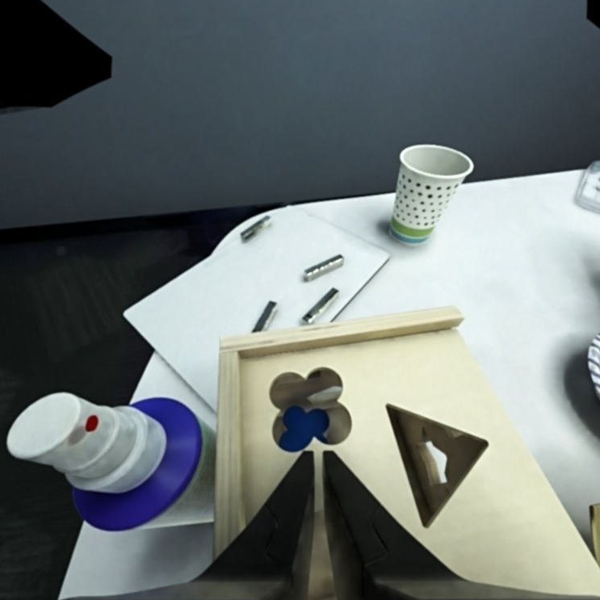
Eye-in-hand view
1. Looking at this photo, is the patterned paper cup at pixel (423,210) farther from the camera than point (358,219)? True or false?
false
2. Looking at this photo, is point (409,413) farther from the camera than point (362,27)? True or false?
false
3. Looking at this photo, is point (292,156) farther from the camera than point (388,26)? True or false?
true
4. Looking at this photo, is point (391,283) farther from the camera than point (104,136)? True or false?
false
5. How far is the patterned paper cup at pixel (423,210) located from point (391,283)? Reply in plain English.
About 4.2 inches apart.
